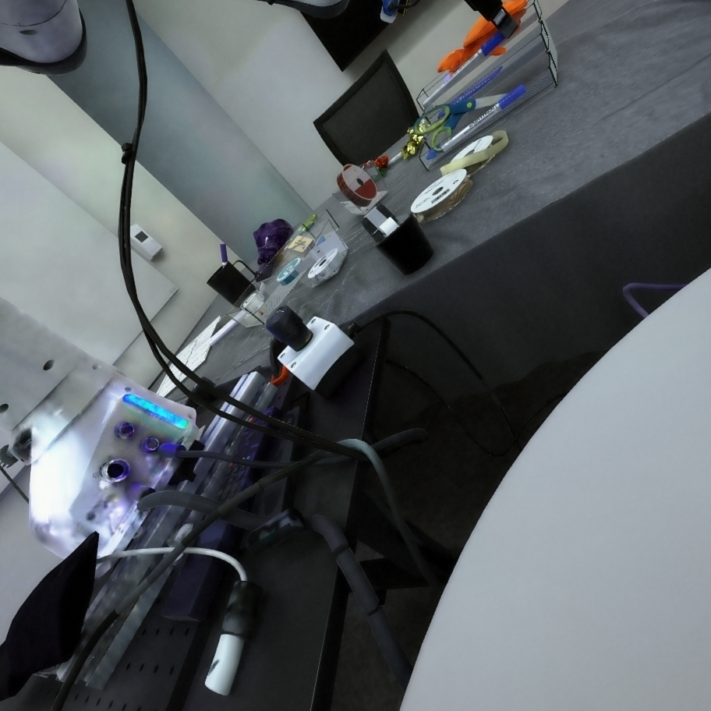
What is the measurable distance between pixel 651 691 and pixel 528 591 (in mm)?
60

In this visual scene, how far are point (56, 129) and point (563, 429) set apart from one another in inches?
72.70

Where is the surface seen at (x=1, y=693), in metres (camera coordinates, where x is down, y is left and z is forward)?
(0.330, 0.345, 0.387)

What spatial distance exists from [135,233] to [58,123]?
462 mm

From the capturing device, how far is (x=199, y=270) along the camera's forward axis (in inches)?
63.87

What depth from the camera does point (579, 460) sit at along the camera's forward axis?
0.241 m

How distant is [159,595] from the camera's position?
39.4cm

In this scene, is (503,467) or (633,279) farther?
(503,467)

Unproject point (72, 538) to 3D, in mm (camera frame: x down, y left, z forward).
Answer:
(175, 272, 377)

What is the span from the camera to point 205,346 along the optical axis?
1.077m

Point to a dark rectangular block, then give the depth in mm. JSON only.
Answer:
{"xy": [206, 569], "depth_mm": 340}

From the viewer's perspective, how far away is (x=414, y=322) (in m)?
0.549

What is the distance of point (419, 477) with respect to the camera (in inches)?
48.80

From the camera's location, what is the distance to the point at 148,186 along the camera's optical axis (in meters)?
1.584

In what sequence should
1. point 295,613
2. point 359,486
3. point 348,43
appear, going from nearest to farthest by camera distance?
point 295,613
point 359,486
point 348,43

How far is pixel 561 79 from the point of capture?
616 millimetres

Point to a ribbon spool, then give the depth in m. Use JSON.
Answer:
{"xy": [443, 192], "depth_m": 0.579}

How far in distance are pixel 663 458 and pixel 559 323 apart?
34.1 centimetres

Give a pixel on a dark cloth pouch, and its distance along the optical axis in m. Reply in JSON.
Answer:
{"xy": [51, 620], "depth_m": 0.298}
